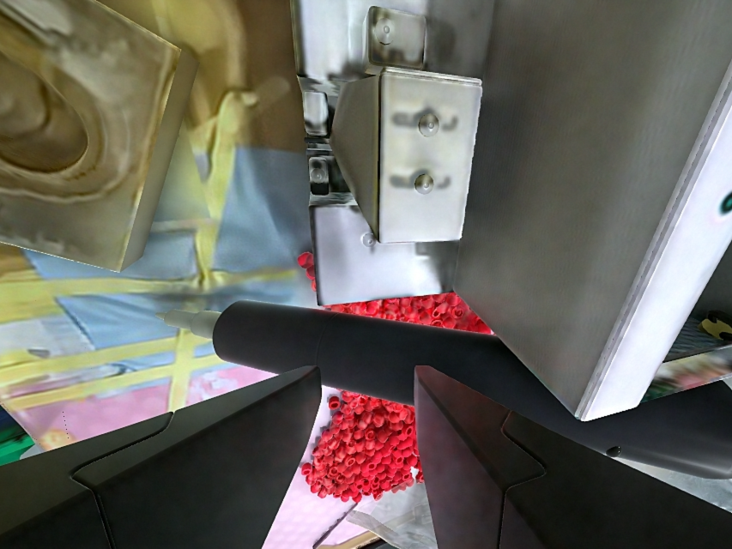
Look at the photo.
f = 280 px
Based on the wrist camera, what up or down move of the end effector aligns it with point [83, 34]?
Up 10.6 cm.
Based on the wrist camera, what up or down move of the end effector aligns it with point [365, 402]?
Down 11.0 cm.
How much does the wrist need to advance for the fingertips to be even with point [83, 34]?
About 4.5 cm.
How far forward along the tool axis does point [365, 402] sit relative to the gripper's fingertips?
About 13.0 cm.
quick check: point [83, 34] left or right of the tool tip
Left.
